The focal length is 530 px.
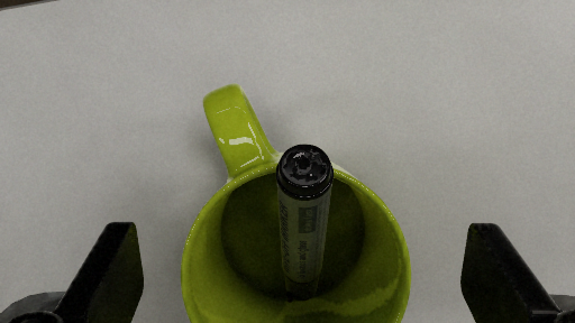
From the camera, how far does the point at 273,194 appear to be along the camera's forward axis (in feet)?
0.917

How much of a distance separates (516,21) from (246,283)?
0.197m

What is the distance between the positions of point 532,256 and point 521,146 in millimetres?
60

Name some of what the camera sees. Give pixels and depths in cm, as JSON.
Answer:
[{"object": "marker", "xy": [299, 241], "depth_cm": 20.1}]

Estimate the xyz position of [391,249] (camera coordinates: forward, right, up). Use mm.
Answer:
(211, 41, -35)

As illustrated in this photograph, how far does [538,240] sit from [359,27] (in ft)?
0.492

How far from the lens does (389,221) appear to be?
0.193m

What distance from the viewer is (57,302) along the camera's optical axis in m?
0.111

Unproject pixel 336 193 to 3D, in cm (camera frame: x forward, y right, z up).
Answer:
(28.0, 2.6, -1.7)

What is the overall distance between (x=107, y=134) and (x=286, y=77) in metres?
0.101

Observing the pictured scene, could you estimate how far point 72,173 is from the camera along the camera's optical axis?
28.7cm

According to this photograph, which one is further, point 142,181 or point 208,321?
point 142,181

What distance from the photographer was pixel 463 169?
0.939 ft

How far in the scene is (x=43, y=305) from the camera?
4.31 inches

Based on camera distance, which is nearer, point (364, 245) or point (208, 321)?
point (208, 321)

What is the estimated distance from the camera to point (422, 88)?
0.283 metres

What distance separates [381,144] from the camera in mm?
285
